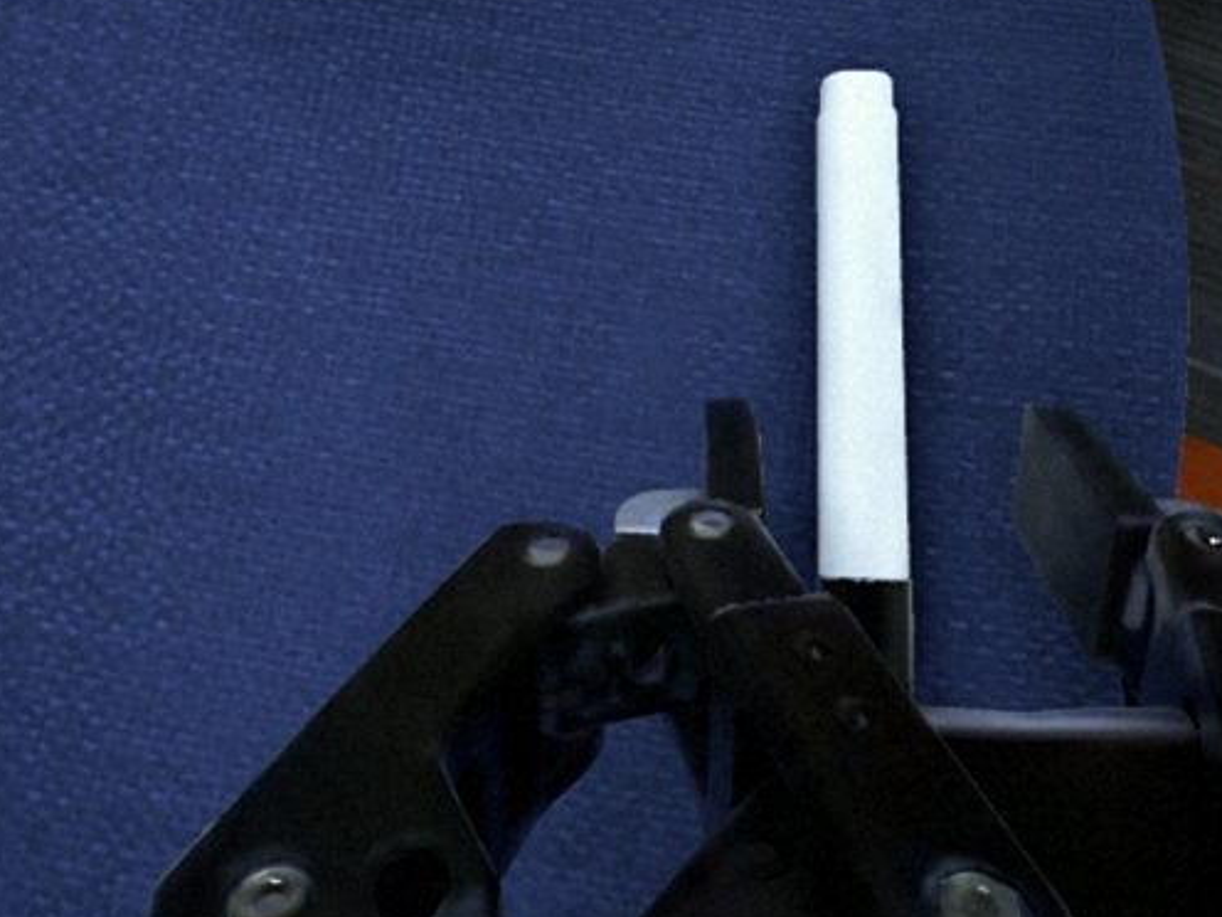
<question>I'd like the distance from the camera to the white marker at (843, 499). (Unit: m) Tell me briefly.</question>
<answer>The z-distance from the camera to the white marker at (843, 499) is 0.205 meters.</answer>
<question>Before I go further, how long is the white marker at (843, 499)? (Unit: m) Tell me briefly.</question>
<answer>The object referred to as the white marker at (843, 499) is roughly 0.105 meters long.</answer>
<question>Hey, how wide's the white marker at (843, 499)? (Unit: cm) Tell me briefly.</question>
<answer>The white marker at (843, 499) is roughly 1.7 centimeters across.</answer>
